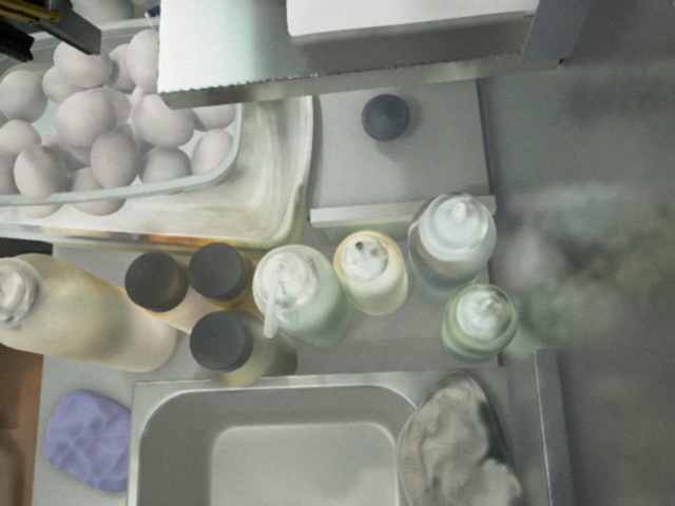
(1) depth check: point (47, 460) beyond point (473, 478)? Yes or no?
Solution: yes
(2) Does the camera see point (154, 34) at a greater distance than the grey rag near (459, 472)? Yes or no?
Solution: yes
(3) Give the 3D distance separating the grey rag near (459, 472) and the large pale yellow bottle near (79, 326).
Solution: ~309 mm
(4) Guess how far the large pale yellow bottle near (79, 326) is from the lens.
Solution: ~489 mm
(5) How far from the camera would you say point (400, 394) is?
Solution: ~520 mm
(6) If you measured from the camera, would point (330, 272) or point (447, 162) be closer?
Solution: point (330, 272)
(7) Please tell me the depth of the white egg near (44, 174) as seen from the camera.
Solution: ~533 mm
